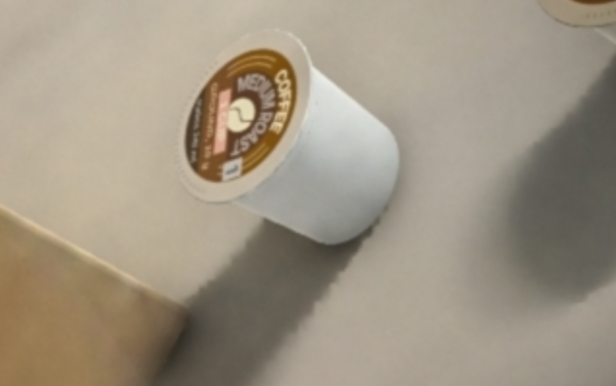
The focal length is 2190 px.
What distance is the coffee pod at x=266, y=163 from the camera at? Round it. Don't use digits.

Fifty-six centimetres

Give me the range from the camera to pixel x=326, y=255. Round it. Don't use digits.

Sixty centimetres

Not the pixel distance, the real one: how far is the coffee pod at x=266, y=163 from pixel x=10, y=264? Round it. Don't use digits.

Eight centimetres

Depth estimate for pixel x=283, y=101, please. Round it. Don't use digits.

Fifty-seven centimetres

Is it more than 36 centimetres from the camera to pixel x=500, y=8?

Yes

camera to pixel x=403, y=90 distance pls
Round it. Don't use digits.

Sixty centimetres

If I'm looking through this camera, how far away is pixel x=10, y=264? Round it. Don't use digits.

Fifty-eight centimetres

